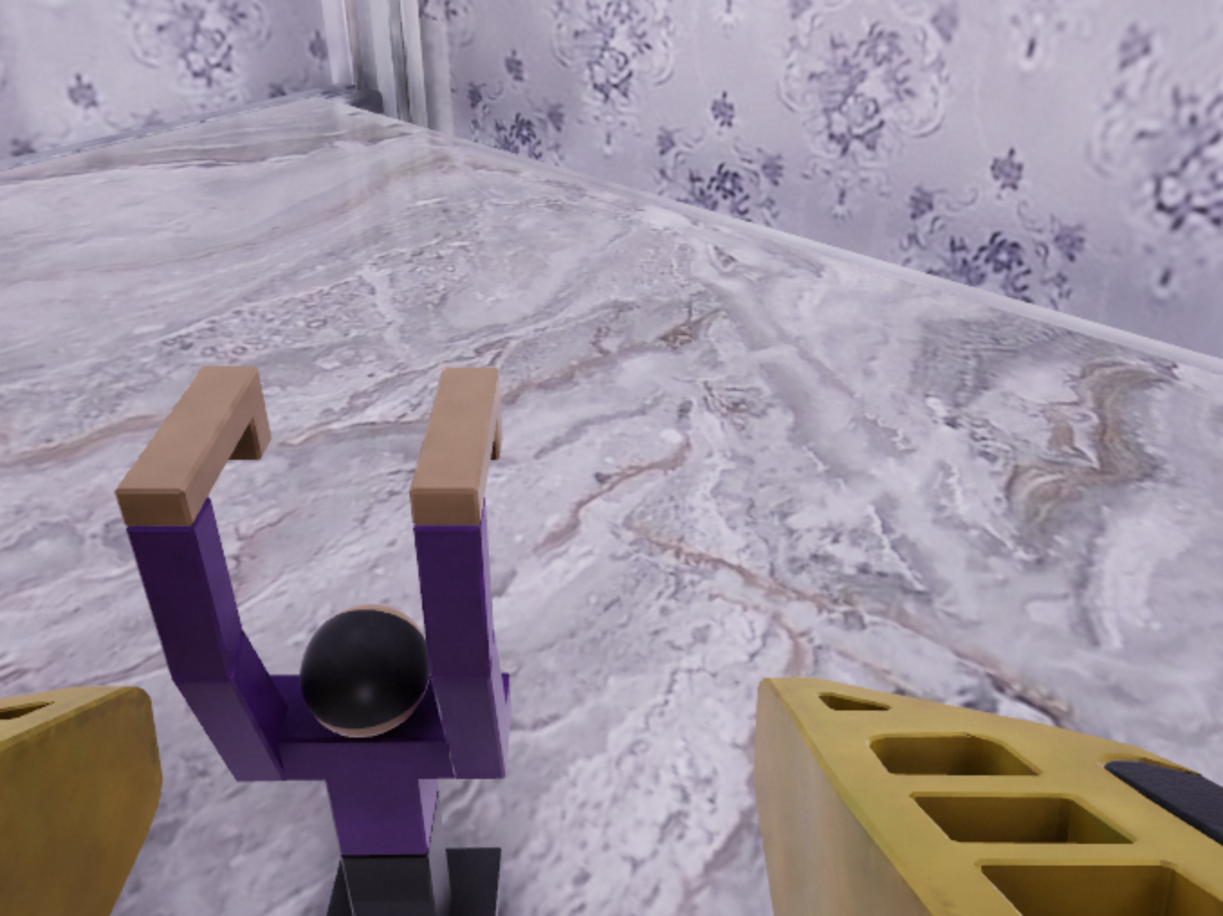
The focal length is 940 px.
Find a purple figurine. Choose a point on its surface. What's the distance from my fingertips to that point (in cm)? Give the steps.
Where the fingertips would meet: at (461, 719), depth ~ 9.9 cm
Purple figurine: at (386, 761), depth ~ 9.0 cm
Ahead = object depth - fingertip depth = 9.0 - 9.9 = -0.9 cm
Right of the fingertips ~ -0.5 cm
Down from the fingertips ~ 0.0 cm
Straight-line distance = sqrt(ahead**2 + right**2 + down**2) = sqrt((-0.9)**2 + (-0.5)**2 + 0.0**2) = 1.0 cm
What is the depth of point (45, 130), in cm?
37.4
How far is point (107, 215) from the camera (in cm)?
30.7
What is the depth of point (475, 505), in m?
0.069
